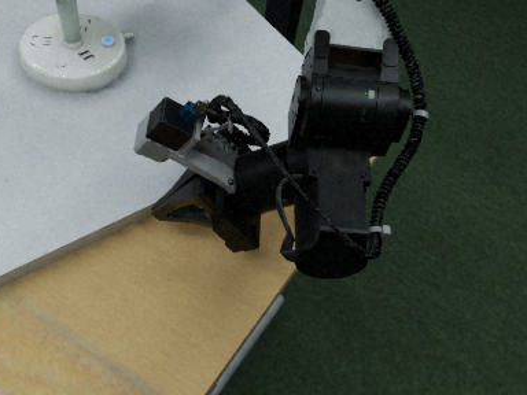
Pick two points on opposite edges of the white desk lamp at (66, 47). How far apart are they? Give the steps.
Physical size: about 11.9 cm
Opposite edges: (29, 26), (117, 76)
Apparent size = sqrt((117 - 29)^2 + (76 - 26)^2) = 101 px
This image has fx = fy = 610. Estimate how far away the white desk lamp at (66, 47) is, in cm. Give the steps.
Depth = focal length * physical size / apparent size = 610 * 11.9 / 101 = 71.9 cm
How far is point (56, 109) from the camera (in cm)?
67.1
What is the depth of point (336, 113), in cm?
44.0
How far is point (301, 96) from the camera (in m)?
0.444
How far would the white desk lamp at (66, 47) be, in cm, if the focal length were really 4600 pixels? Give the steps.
Depth = focal length * physical size / apparent size = 4600 * 11.9 / 101 = 542.0 cm
